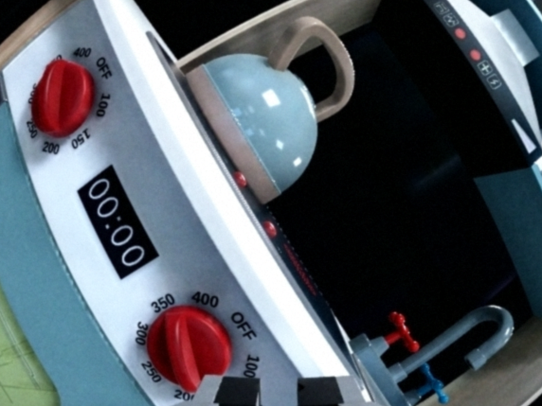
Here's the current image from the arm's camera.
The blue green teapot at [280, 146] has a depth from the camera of 23.3 cm.
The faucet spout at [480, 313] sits 31.3 cm from the camera.
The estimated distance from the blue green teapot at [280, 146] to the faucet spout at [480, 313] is 29.5 cm.
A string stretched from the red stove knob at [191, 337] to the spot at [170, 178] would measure 6.8 cm.
